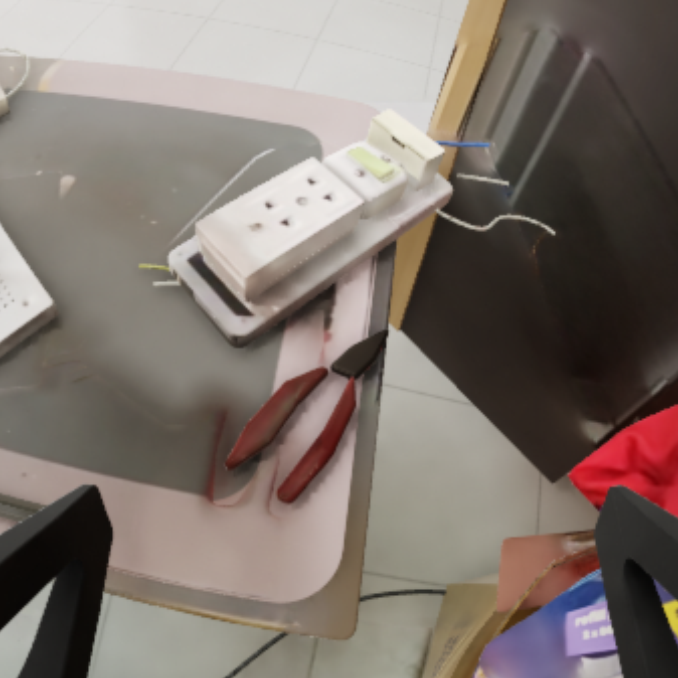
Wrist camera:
I'd like the distance from the camera to point (41, 182).
around 385 millimeters
I'd like the distance from the camera to point (373, 598).
around 787 millimeters
I'd like the distance from the camera to the red handled pliers @ (324, 447).
around 315 millimeters
I'd like the distance from the camera to the white switch board @ (288, 264).
around 346 millimeters
